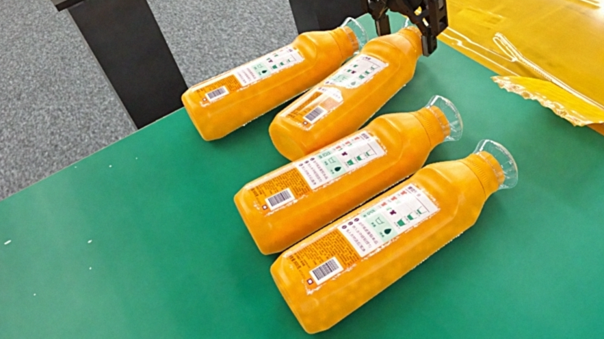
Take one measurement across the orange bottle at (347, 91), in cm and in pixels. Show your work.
True span: about 8.4 cm
Endpoints: (332, 73), (369, 118)
Span in pixels = sqrt((369 - 332)^2 + (118 - 73)^2) = 58 px
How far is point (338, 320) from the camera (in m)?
0.58
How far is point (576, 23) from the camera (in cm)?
88.0
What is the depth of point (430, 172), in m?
0.64
